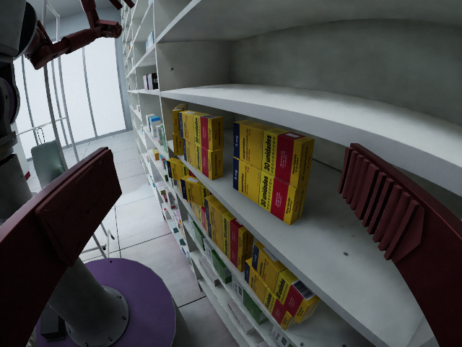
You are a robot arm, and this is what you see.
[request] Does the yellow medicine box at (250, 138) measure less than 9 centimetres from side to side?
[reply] yep
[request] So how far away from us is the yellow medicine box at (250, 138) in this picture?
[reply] about 267 millimetres
